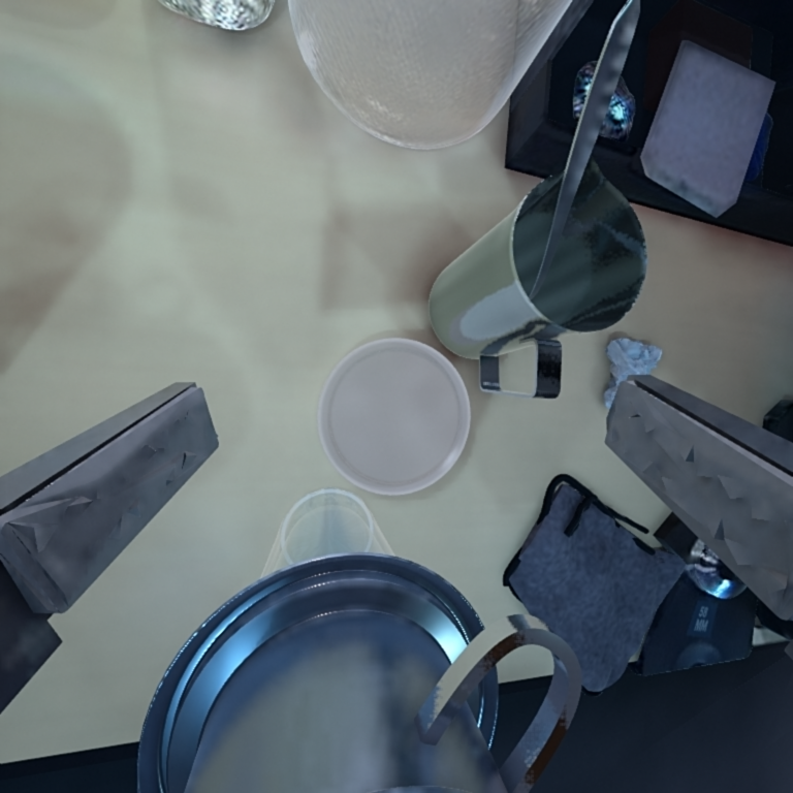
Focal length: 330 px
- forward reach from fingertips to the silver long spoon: 8.9 centimetres
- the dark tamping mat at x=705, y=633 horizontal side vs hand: right
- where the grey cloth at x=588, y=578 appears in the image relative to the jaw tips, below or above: below
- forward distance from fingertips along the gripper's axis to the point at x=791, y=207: 23.2 centimetres
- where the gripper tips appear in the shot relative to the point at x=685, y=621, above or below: above
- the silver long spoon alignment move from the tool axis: right 6.2 centimetres, then up 4.9 centimetres
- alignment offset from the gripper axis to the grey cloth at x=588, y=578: right 13.8 centimetres, then down 19.3 centimetres
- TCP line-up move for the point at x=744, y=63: right 22.2 centimetres, then up 14.2 centimetres
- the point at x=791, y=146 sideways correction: right 30.5 centimetres
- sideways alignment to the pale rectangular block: right 20.4 centimetres
